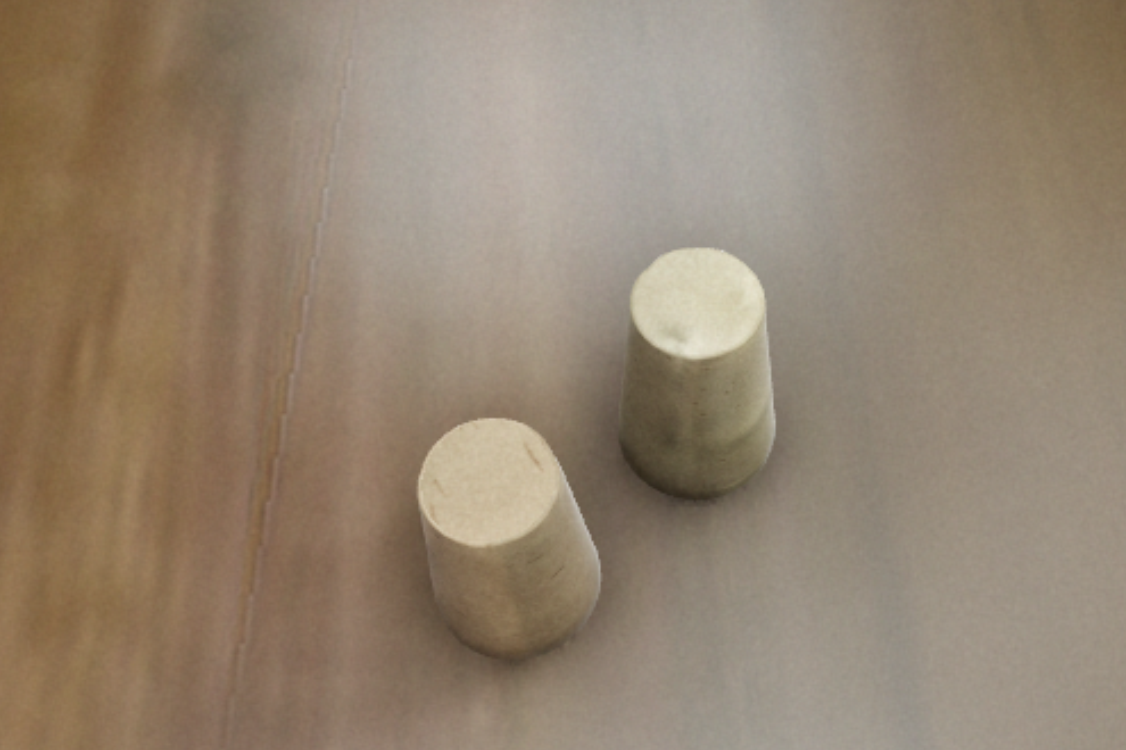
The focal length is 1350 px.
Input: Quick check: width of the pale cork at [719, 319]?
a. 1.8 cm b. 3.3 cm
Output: a
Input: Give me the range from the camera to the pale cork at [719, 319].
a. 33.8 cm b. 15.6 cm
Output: b
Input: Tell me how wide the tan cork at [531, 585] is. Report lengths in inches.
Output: 0.7 in
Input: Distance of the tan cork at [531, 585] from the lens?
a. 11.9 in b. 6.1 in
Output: b
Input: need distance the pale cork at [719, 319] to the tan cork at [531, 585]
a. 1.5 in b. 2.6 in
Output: a
